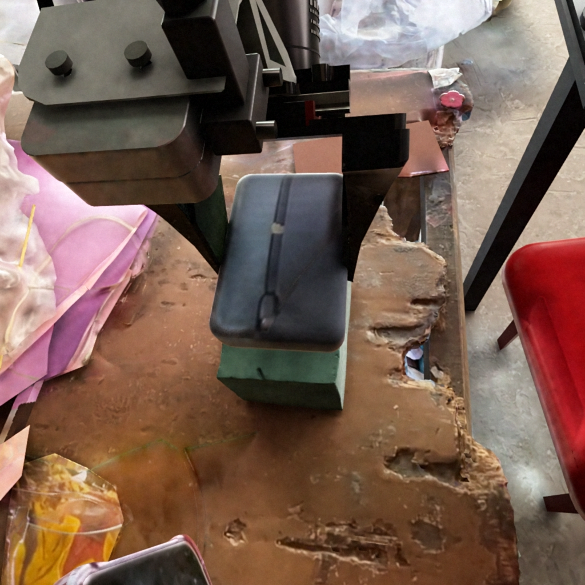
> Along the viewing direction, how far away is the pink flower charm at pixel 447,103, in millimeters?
I'd say 432 millimetres.
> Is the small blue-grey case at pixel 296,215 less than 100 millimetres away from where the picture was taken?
no
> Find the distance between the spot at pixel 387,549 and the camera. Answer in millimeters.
Approximately 275 millimetres.
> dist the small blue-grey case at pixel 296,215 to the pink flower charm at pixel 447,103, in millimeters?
About 288 millimetres.
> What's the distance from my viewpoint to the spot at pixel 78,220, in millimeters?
I'd say 415 millimetres.
